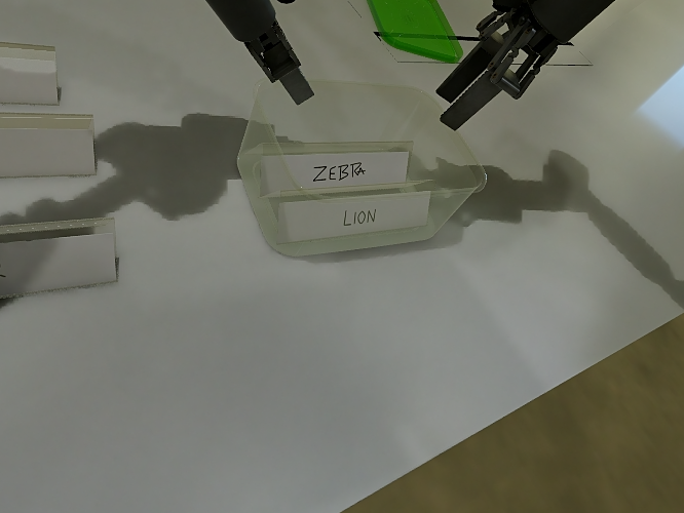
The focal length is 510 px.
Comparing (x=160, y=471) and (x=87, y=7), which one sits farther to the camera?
(x=87, y=7)

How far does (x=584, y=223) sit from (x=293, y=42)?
50.4 centimetres

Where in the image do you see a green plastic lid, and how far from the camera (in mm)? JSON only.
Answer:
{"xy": [414, 9], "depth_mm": 968}

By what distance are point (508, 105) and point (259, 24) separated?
0.616 m

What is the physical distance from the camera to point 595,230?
0.752 meters

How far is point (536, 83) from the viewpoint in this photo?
0.986 m

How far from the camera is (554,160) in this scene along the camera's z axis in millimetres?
830

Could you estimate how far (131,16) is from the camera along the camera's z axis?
0.631m

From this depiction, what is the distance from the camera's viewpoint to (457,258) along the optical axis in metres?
0.600

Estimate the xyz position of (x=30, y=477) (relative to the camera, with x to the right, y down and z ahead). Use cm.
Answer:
(-19.8, 14.1, 32.1)

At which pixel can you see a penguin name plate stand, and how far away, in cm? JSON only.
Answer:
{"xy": [59, 149], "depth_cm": 44.6}

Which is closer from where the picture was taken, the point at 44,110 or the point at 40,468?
the point at 40,468

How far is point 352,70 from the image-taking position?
0.758 meters

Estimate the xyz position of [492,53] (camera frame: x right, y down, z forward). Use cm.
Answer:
(15.0, -20.3, 50.7)

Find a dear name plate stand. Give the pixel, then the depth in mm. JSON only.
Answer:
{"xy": [35, 78], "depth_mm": 482}

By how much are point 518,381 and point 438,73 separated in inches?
21.60

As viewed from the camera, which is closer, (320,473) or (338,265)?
(320,473)

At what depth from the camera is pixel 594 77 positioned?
1124mm

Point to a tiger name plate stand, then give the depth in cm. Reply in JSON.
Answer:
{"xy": [14, 247], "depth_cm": 36.6}

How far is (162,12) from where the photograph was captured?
661 mm

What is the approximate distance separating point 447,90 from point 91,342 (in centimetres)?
41.6
